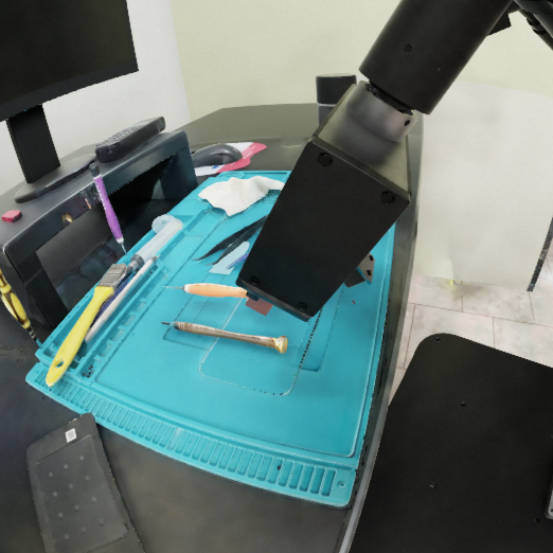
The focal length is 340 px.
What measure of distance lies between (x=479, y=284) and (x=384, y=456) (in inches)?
40.94

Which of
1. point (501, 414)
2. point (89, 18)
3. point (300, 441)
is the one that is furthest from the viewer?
point (501, 414)

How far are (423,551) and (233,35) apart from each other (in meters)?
1.537

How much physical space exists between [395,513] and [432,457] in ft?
0.420

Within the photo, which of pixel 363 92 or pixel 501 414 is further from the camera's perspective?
pixel 501 414

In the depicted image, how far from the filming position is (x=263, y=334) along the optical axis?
27.8 centimetres

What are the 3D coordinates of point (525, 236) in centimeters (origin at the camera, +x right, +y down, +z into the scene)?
(96.0, -15.7, 107.2)

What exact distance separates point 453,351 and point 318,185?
72.1 centimetres

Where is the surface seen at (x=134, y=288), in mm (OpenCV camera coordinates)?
(-155, 13, 352)

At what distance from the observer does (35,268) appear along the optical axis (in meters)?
0.292

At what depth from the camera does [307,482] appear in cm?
17.7

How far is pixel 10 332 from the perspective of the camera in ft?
1.065

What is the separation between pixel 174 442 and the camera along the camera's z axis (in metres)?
0.208

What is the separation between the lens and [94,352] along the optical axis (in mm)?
273

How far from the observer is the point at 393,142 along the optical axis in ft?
0.503

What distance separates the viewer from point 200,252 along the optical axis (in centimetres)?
39.0

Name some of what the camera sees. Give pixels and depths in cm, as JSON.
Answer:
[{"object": "clear syringe", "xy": [143, 257], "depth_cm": 36.6}, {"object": "black computer mouse", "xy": [229, 152], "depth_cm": 63.5}, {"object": "white cloth", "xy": [255, 188], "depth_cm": 47.3}, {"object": "black cordless phone", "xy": [139, 136], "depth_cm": 43.5}, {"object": "black curved tweezers", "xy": [250, 231], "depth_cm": 39.9}, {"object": "orange screwdriver", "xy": [209, 288], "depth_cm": 29.3}]

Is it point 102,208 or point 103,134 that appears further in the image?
point 103,134
